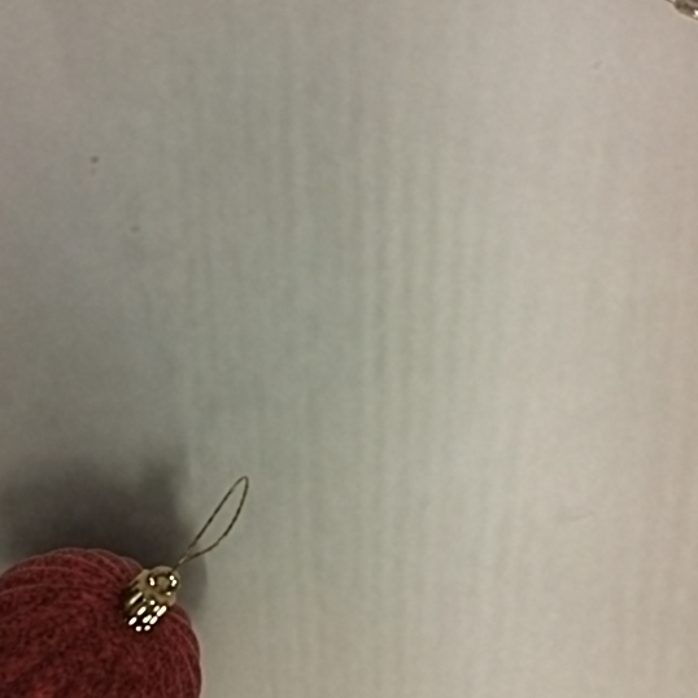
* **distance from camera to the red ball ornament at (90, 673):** 21.4 centimetres
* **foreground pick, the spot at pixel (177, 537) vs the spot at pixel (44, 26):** The spot at pixel (44, 26)
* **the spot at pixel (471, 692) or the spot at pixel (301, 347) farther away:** The spot at pixel (471, 692)
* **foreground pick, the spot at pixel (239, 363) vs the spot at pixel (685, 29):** The spot at pixel (685, 29)
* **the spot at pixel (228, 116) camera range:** 20.1 centimetres
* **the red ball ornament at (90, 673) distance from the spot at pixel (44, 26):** 12.9 centimetres
